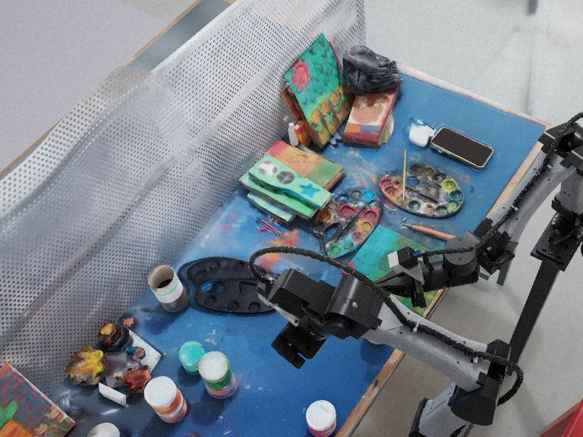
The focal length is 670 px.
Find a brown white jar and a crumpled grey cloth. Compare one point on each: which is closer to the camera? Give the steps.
Brown white jar: at (174, 294), depth ≈ 153.3 cm
Crumpled grey cloth: at (357, 71), depth ≈ 180.4 cm
Compare the depths: 153.3 < 180.4
Closer to the camera: brown white jar
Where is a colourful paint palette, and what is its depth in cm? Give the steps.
Position in the image: (362, 218)
Edges: (321, 236), (380, 201)
Apparent size = √((380 - 321)² + (236 - 201)²) = 69 px
True size ≈ 18.0 cm
Distance from the camera = focal length · true size / apparent size = 670 · 18.0 / 69 = 174.8 cm
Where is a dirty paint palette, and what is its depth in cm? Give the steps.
Position in the image: (428, 193)
Edges: (386, 175), (462, 205)
Apparent size = √((462 - 386)² + (205 - 175)²) = 82 px
True size ≈ 20.7 cm
Distance from the camera = focal length · true size / apparent size = 670 · 20.7 / 82 = 169.1 cm
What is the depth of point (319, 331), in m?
1.040
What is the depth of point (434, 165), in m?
1.752
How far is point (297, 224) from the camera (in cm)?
169.3
